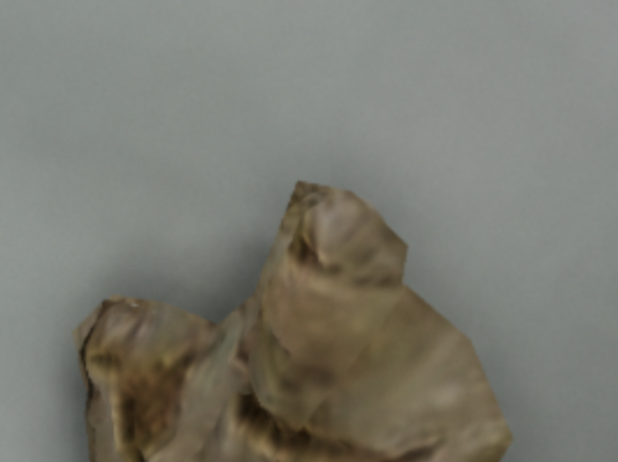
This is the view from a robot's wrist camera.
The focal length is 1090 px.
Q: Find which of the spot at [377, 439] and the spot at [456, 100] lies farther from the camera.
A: The spot at [456, 100].
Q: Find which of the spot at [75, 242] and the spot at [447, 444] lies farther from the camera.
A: The spot at [75, 242].
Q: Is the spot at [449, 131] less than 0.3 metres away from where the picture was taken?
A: Yes.
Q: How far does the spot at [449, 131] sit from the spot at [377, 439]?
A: 0.067 metres.
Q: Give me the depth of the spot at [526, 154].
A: 0.210 metres.
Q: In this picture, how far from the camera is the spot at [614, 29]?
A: 0.207 metres.
